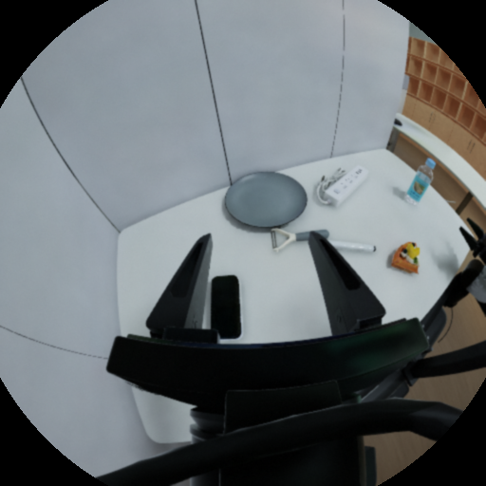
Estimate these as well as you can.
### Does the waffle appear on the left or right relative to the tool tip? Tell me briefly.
right

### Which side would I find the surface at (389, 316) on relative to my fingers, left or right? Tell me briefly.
Should be right.

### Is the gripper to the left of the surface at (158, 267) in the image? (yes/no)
No

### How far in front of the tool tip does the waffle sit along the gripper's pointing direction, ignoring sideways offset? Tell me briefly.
Around 12.9 centimeters forward.

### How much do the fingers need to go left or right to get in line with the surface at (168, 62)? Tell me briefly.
From here, 16.6 centimeters left.

